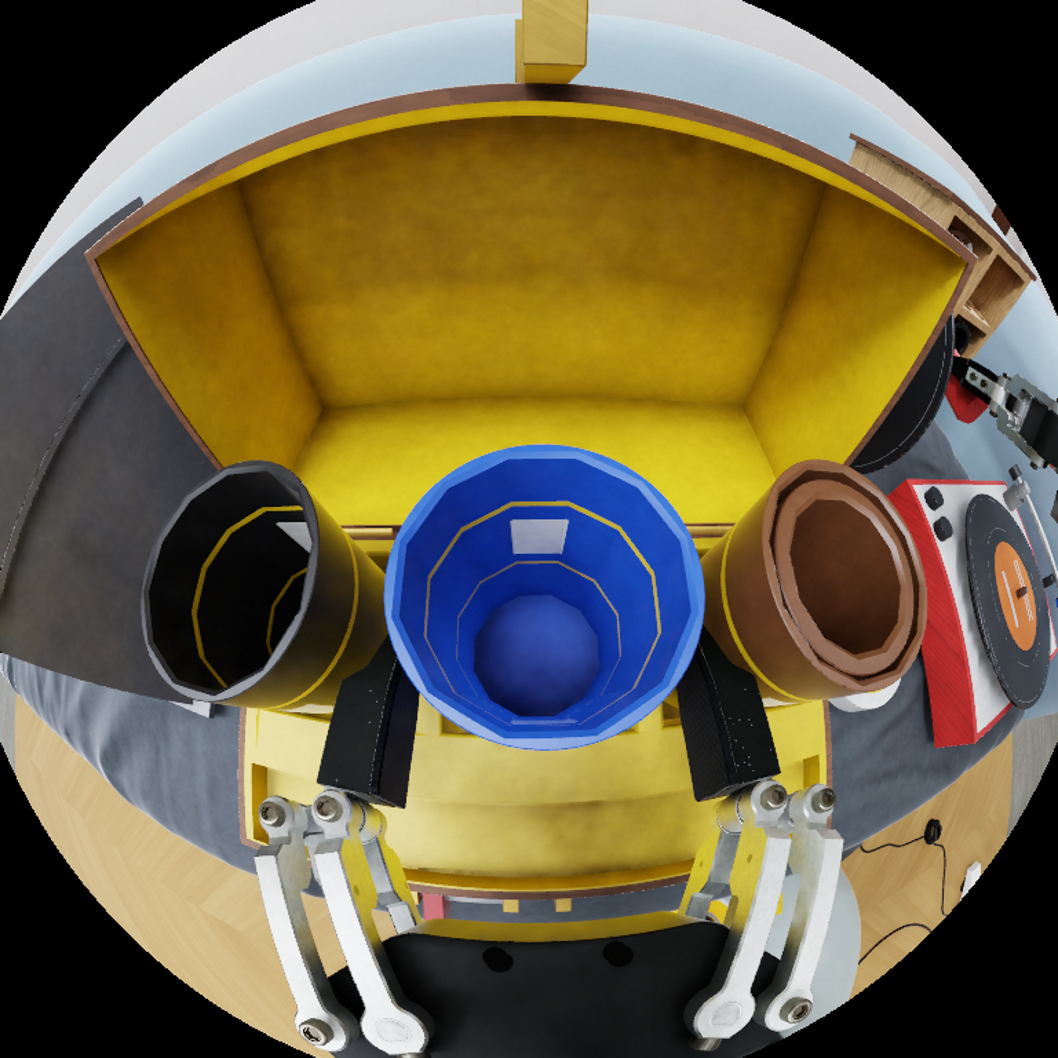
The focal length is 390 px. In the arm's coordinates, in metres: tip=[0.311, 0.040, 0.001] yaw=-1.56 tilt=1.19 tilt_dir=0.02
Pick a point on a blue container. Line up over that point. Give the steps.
Blue container: pixel (602, 591)
Where the gripper would land: (544, 631)
Offset right in the picture ~ 0.021 m
Offset up in the picture ~ 0.006 m
Picture right, in the arm's axes = (cos(yaw), sin(yaw)) = (cos(-1.56), sin(-1.56)) = (0.011, -1.000)
Picture up, in the arm's axes = (-sin(yaw), cos(yaw)) = (1.000, 0.011)
Move = offset right * picture right + offset up * picture up = 0.021 * (0.011, -1.000) + 0.006 * (1.000, 0.011) = (0.006, -0.021) m
Target = tip + move = (0.311, 0.040) + (0.006, -0.021) = (0.317, 0.019) m
Distance to move = sqrt(0.006**2 + (-0.021)**2) = 0.022 m
Lined up to begin with (within 0.02 m)? 0.022 >= 0.02, so no
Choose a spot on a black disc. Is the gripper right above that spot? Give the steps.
Black disc: pixel (973, 550)
Where the gripper would land: (544, 631)
Offset right in the picture ~ 0.294 m
Offset up in the picture ~ 0.013 m
Picture right, in the arm's axes = (cos(yaw), sin(yaw)) = (cos(-1.56), sin(-1.56)) = (0.011, -1.000)
Picture up, in the arm's axes = (-sin(yaw), cos(yaw)) = (1.000, 0.011)
Move = offset right * picture right + offset up * picture up = 0.294 * (0.011, -1.000) + 0.013 * (1.000, 0.011) = (0.016, -0.294) m
Target = tip + move = (0.311, 0.040) + (0.016, -0.294) = (0.327, -0.254) m
Distance to move = sqrt(0.016**2 + (-0.294)**2) = 0.294 m
Lined up (within 0.02 m)? 0.294 >= 0.02, so no
